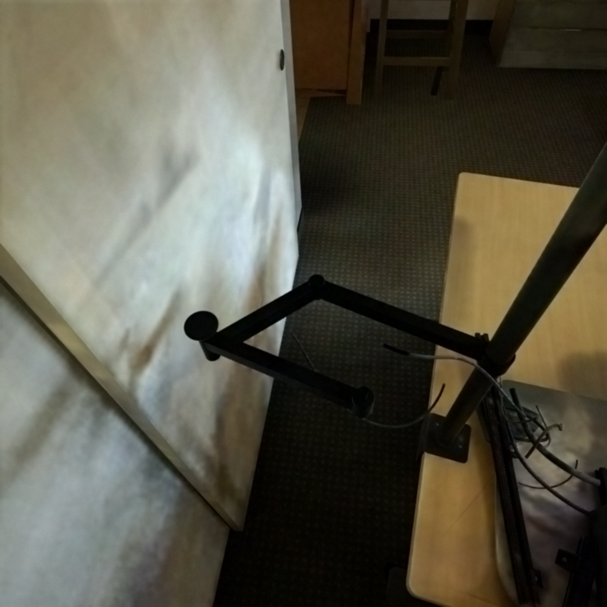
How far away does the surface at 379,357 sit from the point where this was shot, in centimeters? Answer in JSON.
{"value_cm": 178.9}
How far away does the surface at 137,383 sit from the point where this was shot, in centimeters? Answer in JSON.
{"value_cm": 62.2}
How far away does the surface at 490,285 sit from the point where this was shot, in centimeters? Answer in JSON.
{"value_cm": 105.0}
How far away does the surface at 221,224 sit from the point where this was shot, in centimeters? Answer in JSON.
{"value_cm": 93.2}
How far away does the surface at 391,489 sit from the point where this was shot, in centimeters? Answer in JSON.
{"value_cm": 148.0}
